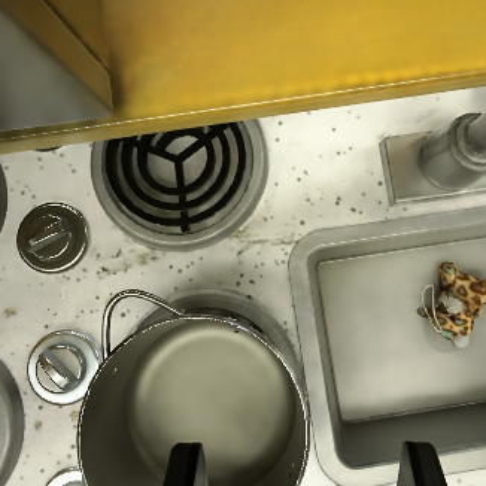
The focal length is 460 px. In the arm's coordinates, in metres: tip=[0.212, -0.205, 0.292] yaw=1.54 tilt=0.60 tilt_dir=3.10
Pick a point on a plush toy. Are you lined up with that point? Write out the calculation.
Plush toy: at (443, 312)
Going straight down, the gripper lands at: (289, 330)
Gap right in the image: about 0.128 m
Gap up in the image: about 0.010 m
Image right, in the arm's axes = (cos(yaw), sin(yaw)) = (cos(1.54), sin(1.54)) = (0.031, 1.000)
Image up, in the arm's axes = (-sin(yaw), cos(yaw)) = (-1.000, 0.031)
Move = gap right * image right + gap up * image up = 0.128 * (0.031, 1.000) + 0.010 * (-1.000, 0.031) = (-0.006, 0.128) m
Target = tip + move = (0.212, -0.205) + (-0.006, 0.128) = (0.206, -0.077) m
Distance to move = sqrt((-0.006)^2 + 0.128^2) = 0.128 m
Lined up (within 0.02 m)? 0.128 >= 0.02, so no
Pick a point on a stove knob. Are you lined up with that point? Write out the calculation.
Stove knob: at (66, 370)
Going straight down, the gripper lands at: (289, 330)
Gap right in the image: about -0.156 m
Gap up in the image: about -0.026 m
Image right, in the arm's axes = (cos(yaw), sin(yaw)) = (cos(1.54), sin(1.54)) = (0.031, 1.000)
Image up, in the arm's axes = (-sin(yaw), cos(yaw)) = (-1.000, 0.031)
Move = gap right * image right + gap up * image up = -0.156 * (0.031, 1.000) + (-0.026) * (-1.000, 0.031) = (0.021, -0.157) m
Target = tip + move = (0.212, -0.205) + (0.021, -0.157) = (0.233, -0.362) m
Distance to move = sqrt(0.021^2 + (-0.157)^2) = 0.158 m
Lined up (within 0.02 m)? 0.158 >= 0.02, so no
